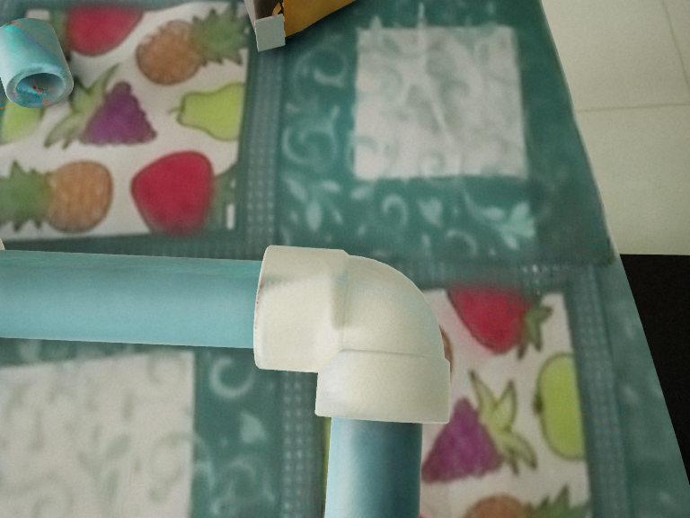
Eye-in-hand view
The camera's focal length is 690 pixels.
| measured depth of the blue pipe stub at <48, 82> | 234 mm. |
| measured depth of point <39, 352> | 207 mm. |
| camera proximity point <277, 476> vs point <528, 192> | Point <277, 476>. |
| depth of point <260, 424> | 203 mm. |
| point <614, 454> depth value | 204 mm. |
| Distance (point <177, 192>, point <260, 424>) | 80 mm. |
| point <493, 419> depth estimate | 206 mm. |
